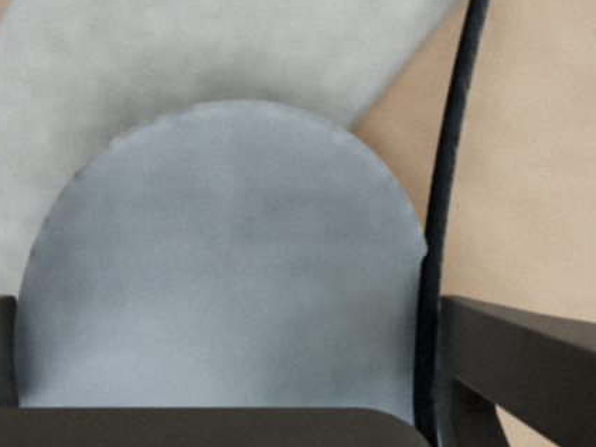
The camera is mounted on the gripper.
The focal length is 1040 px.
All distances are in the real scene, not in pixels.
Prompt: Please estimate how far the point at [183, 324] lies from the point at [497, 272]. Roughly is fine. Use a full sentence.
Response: Between the point at [183, 324] and the point at [497, 272], the distance is 3 inches.

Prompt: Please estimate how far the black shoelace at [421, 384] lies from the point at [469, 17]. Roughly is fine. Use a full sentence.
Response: Between the black shoelace at [421, 384] and the point at [469, 17], the distance is 2 inches.

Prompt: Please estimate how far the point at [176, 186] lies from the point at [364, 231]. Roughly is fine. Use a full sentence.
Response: Between the point at [176, 186] and the point at [364, 231], the distance is 1 inch.

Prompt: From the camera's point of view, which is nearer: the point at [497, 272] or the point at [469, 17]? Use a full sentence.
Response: Of the point at [497, 272] and the point at [469, 17], the shallower in depth is the point at [469, 17].

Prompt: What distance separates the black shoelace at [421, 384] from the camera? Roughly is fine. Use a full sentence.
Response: From where the picture was taken, the black shoelace at [421, 384] is about 5 inches away.

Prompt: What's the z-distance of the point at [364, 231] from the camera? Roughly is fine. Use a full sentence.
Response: The picture puts the point at [364, 231] at a depth of 5 inches.

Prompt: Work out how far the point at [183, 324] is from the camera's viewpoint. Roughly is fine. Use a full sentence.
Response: The distance from the camera to the point at [183, 324] is 6 inches.

